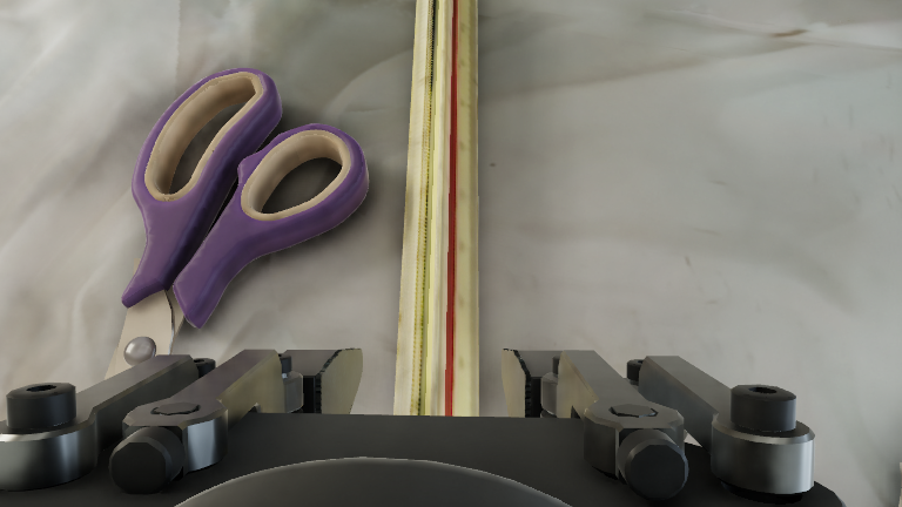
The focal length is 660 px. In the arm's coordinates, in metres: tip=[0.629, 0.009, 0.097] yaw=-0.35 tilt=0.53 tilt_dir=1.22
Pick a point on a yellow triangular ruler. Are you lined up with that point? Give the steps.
Yellow triangular ruler: at (442, 284)
Spot straight below the gripper: (433, 375)
Gap right in the image ≈ 0.003 m
Gap up in the image ≈ 0.024 m
Image right, in the arm's axes = (cos(yaw), sin(yaw)) = (cos(-0.35), sin(-0.35)) = (0.939, -0.343)
Image up, in the arm's axes = (-sin(yaw), cos(yaw)) = (0.343, 0.939)
Move = gap right * image right + gap up * image up = 0.003 * (0.939, -0.343) + 0.024 * (0.343, 0.939) = (0.011, 0.022) m
Target = tip + move = (0.629, 0.009) + (0.011, 0.022) = (0.640, 0.031) m
Length of the move = sqrt(0.011^2 + 0.022^2) = 0.025 m
Lined up (within 0.02 m)? 0.025 >= 0.02, so no
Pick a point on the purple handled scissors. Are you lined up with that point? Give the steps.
Purple handled scissors: at (166, 276)
Spot straight below the gripper: (433, 375)
Gap right in the image ≈ -0.085 m
Gap up in the image ≈ 0.031 m
Image right, in the arm's axes = (cos(yaw), sin(yaw)) = (cos(-0.35), sin(-0.35)) = (0.939, -0.343)
Image up, in the arm's axes = (-sin(yaw), cos(yaw)) = (0.343, 0.939)
Move = gap right * image right + gap up * image up = -0.085 * (0.939, -0.343) + 0.031 * (0.343, 0.939) = (-0.069, 0.058) m
Target = tip + move = (0.629, 0.009) + (-0.069, 0.058) = (0.560, 0.067) m
Length of the move = sqrt((-0.069)^2 + 0.058^2) = 0.090 m
Lined up (within 0.02 m)? 0.090 >= 0.02, so no
